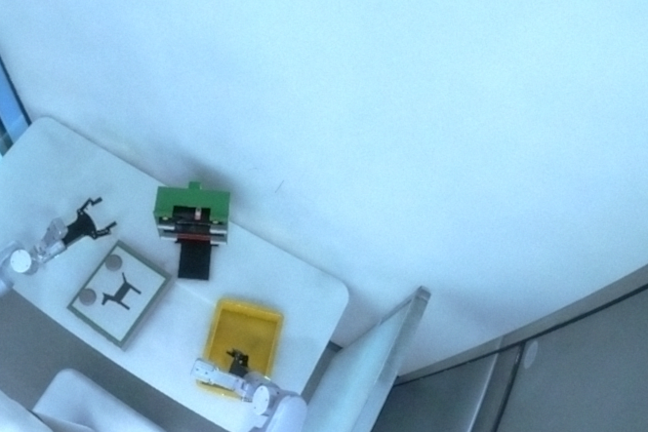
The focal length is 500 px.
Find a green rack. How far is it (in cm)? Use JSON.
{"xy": [195, 248], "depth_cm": 140.1}
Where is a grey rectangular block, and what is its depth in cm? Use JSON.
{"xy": [106, 291], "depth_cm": 125.5}
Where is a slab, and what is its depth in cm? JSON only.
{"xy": [164, 290], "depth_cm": 129.5}
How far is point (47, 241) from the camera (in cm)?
112.7
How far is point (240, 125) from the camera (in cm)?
103.6
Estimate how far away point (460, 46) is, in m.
0.618
